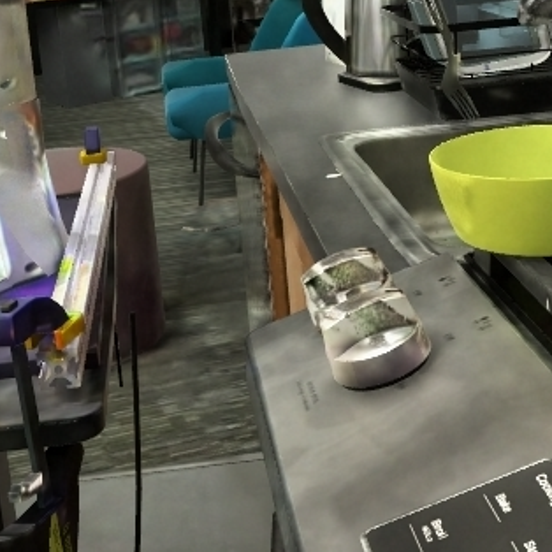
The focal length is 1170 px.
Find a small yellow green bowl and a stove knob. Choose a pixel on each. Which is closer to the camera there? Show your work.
Small yellow green bowl: pixel (496, 169), depth ~ 70.3 cm
Stove knob: pixel (373, 334), depth ~ 58.4 cm
Comparison: 58.4 < 70.3
Closer: stove knob
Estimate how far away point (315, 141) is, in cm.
143.7
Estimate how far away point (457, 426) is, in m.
0.515
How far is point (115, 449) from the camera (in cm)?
255.4
